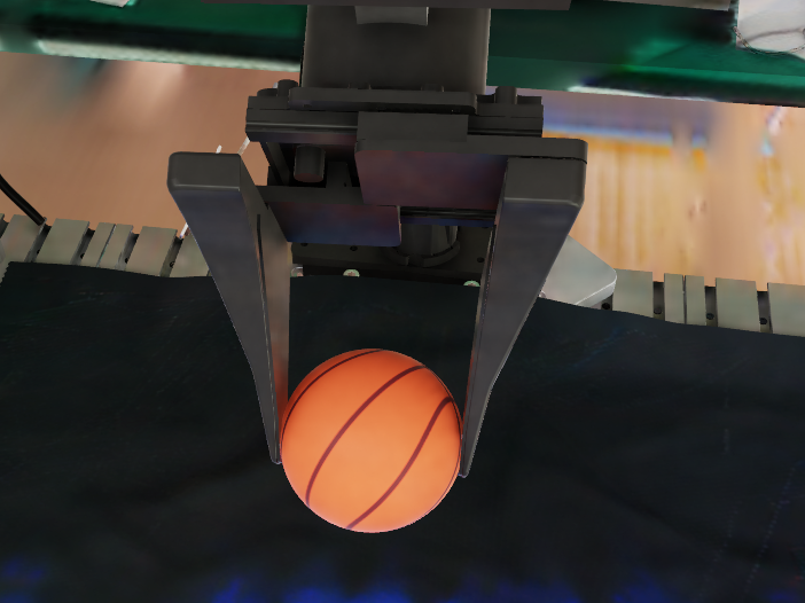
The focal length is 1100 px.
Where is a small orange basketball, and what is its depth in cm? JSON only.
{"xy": [345, 429], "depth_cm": 34.8}
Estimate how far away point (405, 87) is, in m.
0.312
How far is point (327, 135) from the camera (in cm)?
30.0
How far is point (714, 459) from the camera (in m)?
0.770
